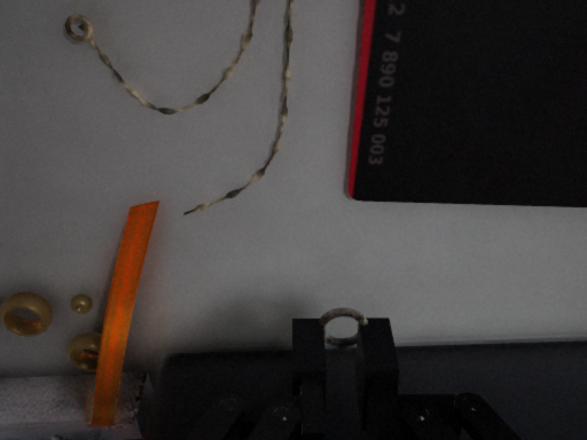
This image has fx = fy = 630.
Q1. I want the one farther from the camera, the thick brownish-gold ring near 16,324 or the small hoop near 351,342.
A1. the thick brownish-gold ring

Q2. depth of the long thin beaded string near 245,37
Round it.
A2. approx. 13cm

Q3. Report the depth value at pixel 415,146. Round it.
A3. approx. 15cm

